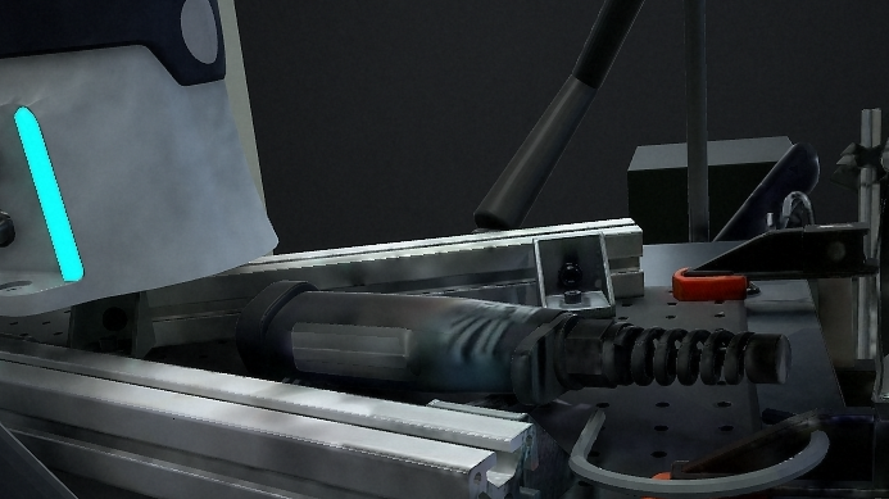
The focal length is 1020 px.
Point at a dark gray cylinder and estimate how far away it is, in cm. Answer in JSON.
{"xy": [291, 338], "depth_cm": 46.5}
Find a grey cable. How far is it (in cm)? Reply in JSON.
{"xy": [662, 489], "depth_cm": 29.6}
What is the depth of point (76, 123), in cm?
43.9
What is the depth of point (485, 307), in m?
0.429
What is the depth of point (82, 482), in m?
0.420
